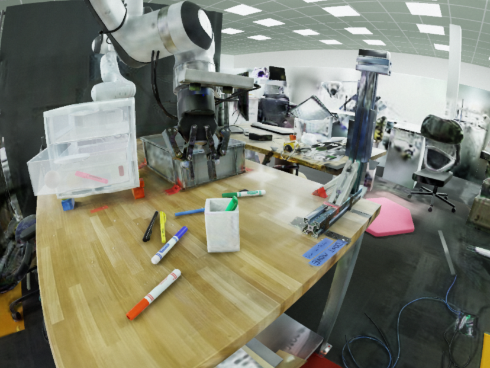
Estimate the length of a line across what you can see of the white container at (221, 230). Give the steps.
True span ≈ 11.7 cm
Edges: (221, 197), (222, 252)
Apparent span = sqrt((222 - 221)^2 + (252 - 197)^2) = 55 px
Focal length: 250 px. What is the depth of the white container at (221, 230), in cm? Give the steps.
Depth = focal length * true span / apparent span = 250 * 11.7 / 55 = 53.2 cm
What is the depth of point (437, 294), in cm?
123.0
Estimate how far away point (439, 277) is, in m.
1.383
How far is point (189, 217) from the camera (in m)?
0.628
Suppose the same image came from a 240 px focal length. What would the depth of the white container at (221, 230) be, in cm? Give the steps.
Depth = focal length * true span / apparent span = 240 * 11.7 / 55 = 51.1 cm
